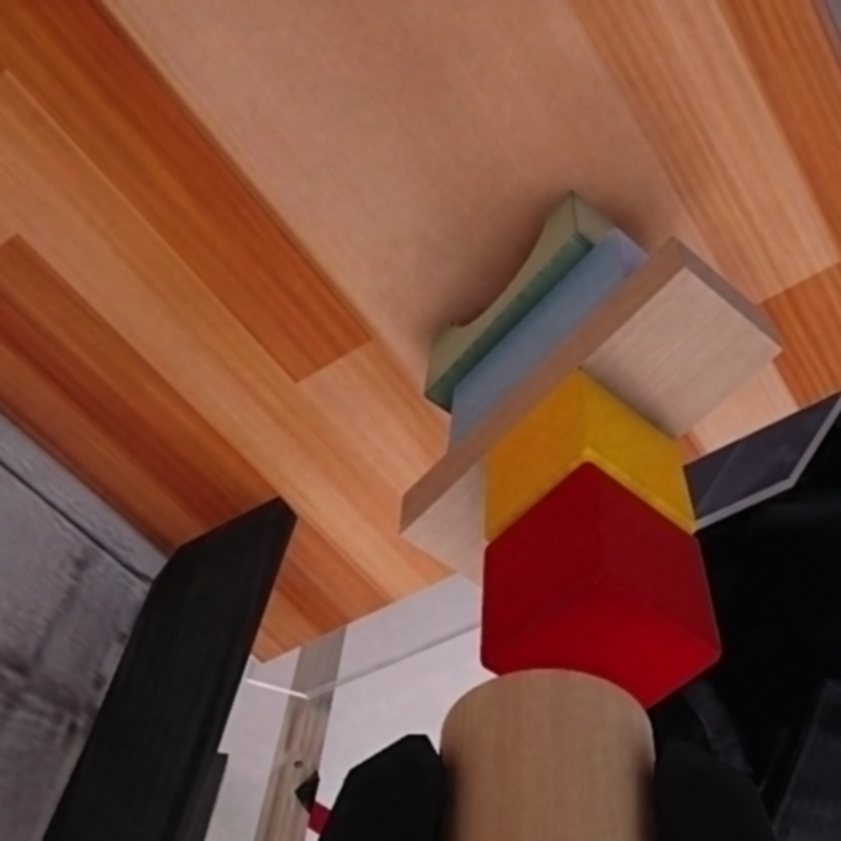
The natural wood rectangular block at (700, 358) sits 10.0 cm from the gripper's fingertips.
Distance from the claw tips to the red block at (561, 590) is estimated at 3.7 cm.
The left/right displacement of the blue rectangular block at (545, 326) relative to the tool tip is 0.1 cm left.
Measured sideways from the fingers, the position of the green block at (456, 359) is 2.4 cm left.
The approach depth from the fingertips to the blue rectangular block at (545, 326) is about 12.3 cm.
